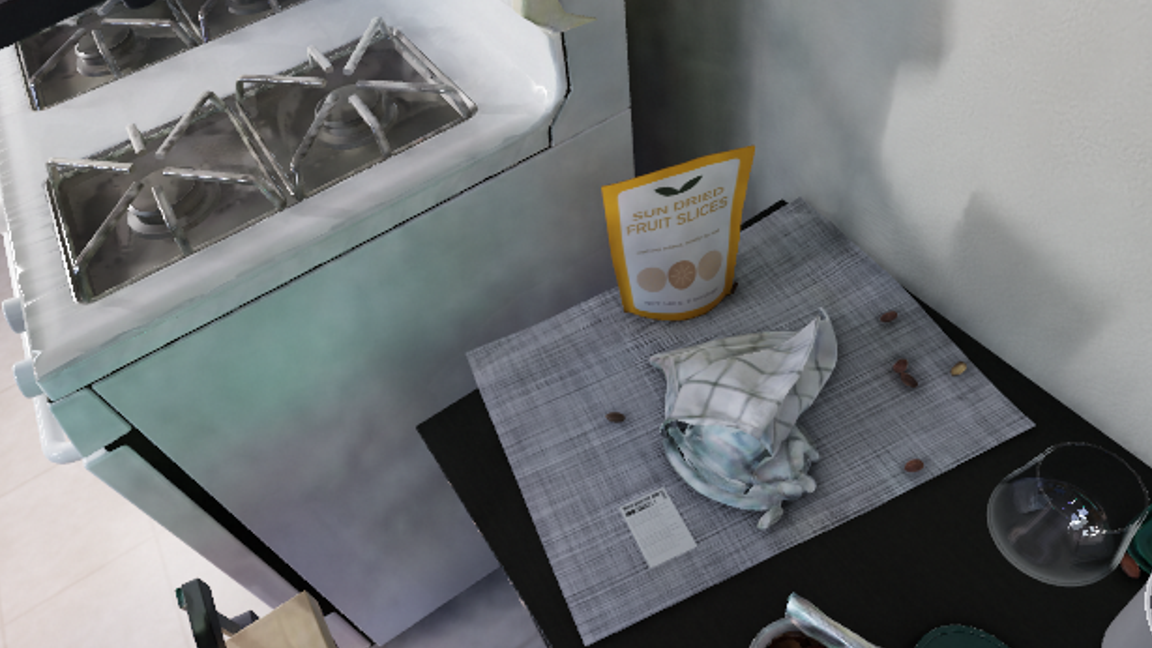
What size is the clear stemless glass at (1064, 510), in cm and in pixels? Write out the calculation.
Actual size ≈ 11.0 cm
Opposite edges: (1028, 575), (1100, 447)
Size in pixels = √((1100 - 1028)² + (575 - 447)²) = 147 px
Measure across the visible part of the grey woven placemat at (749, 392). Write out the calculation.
Actual size ≈ 44.6 cm
Opposite edges: (524, 500), (923, 309)
Size in pixels = √((923 - 524)² + (500 - 309)²) = 442 px
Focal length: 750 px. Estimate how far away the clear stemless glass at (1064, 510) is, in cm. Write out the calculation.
Distance = focal length · actual size / size in pixels = 750 · 11.0 / 147 = 56.1 cm
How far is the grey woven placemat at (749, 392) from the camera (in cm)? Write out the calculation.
Distance = focal length · actual size / size in pixels = 750 · 44.6 / 442 = 75.7 cm
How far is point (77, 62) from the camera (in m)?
1.027
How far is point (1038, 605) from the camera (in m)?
0.587
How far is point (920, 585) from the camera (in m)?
0.608
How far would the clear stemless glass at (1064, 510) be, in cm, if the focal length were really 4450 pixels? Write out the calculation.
Distance = focal length · actual size / size in pixels = 4450 · 11.0 / 147 = 333.0 cm
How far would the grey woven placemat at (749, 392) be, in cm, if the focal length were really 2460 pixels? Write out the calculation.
Distance = focal length · actual size / size in pixels = 2460 · 44.6 / 442 = 248.2 cm
